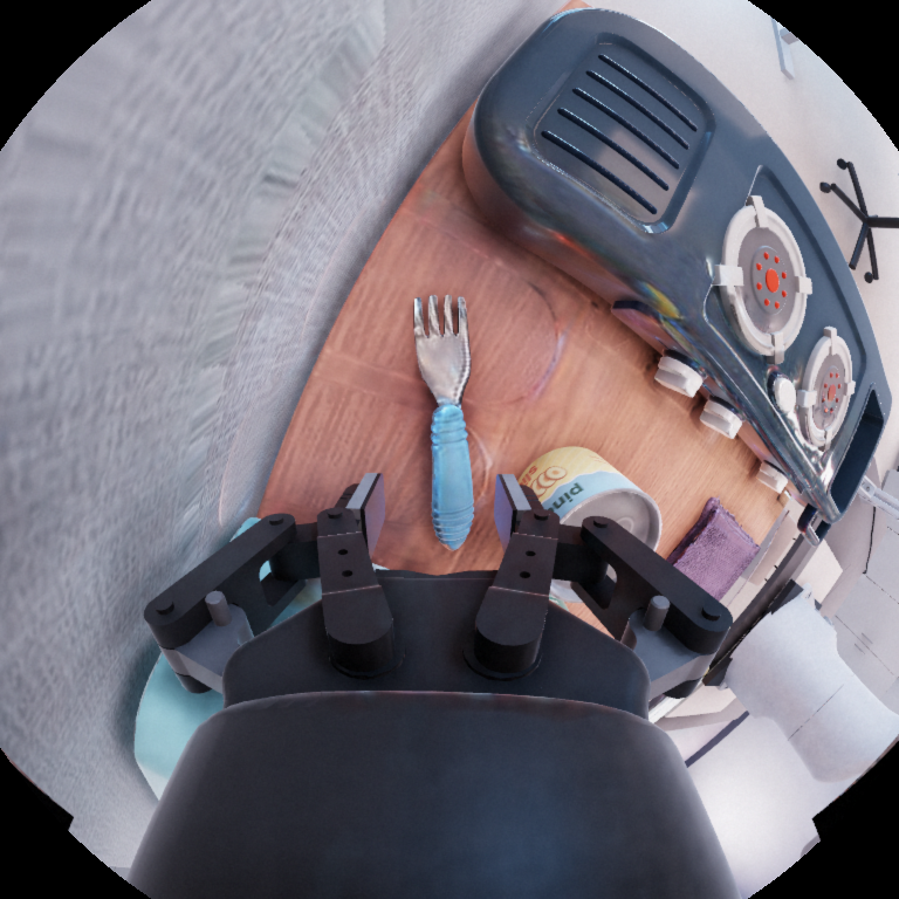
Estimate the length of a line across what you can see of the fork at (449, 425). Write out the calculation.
True size: about 11.2 cm
Edge pixels: (441, 334), (460, 545)
Size in the image = sqrt((460 - 441)^2 + (545 - 334)^2) = 212 px
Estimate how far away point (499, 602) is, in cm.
6.4
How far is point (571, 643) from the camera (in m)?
0.063
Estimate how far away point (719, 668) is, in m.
0.318
